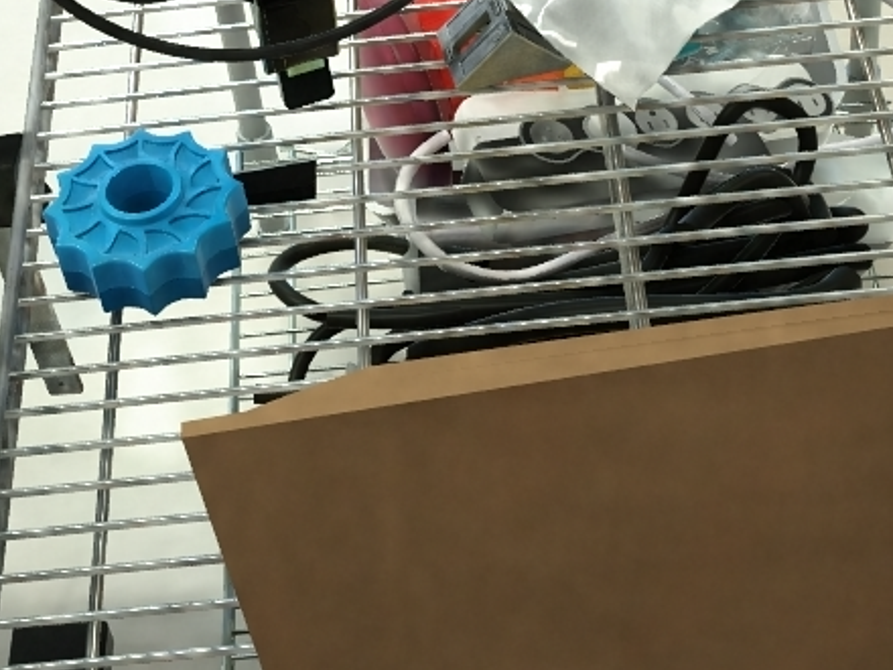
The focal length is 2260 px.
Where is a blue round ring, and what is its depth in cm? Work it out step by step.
Location: (139, 193)
Endpoints: (55, 255), (243, 187)
Span in the image = √((243 - 55)² + (255 - 187)²) = 200 px
Actual span ≈ 8.2 cm
Depth = focal length × actual span / span in the image = 2260 × 8.2 / 200 = 92.7 cm
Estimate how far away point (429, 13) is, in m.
1.580
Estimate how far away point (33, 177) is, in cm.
102.4
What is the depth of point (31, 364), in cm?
185.1
